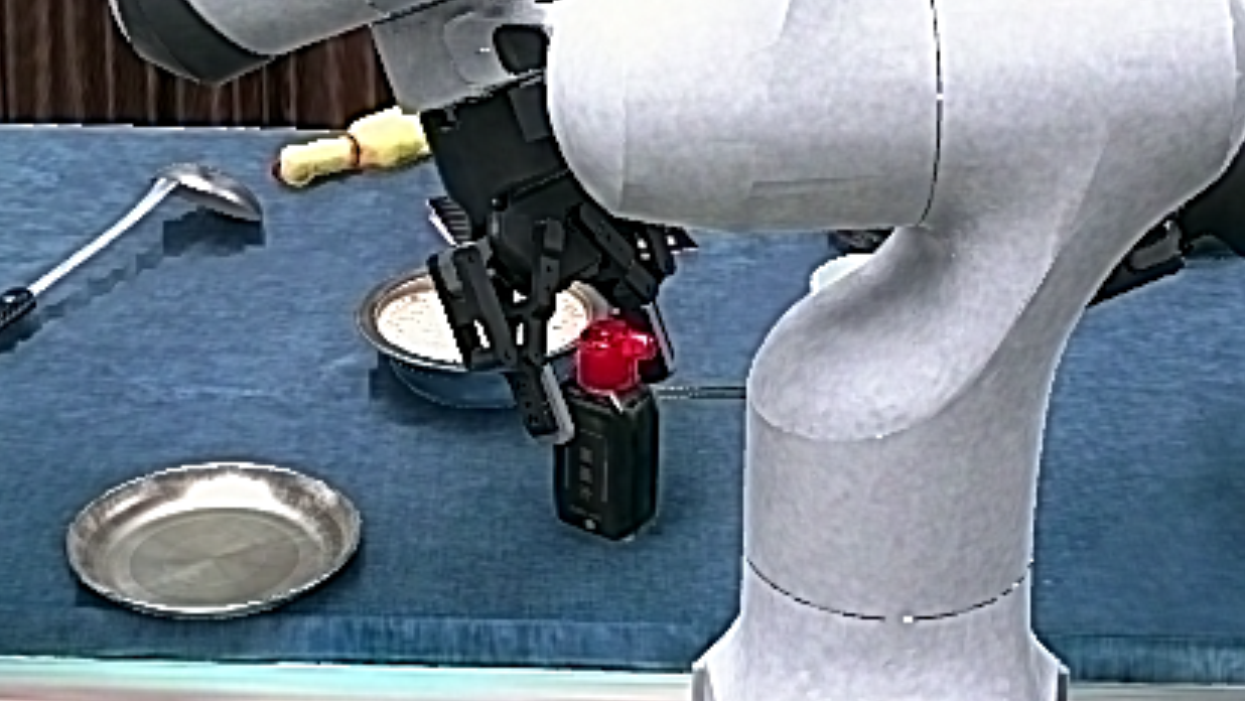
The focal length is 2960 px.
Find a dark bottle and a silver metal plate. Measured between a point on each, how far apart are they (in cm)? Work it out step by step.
Dark bottle: pixel (620, 427), depth ≈ 139.8 cm
Silver metal plate: pixel (285, 524), depth ≈ 143.6 cm
Offset in the image plane ≈ 17.2 cm
Depth offset = 143.6 − 139.8 = 3.8 cm
Straight-line distance = √(offset in the image plane² + depth offset²) = √(17.2² + 3.8²) = 17.6 cm
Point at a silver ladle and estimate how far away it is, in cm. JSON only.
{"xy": [237, 203], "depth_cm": 178.1}
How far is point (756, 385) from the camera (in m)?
1.094
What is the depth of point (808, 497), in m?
1.075
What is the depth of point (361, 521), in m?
1.440
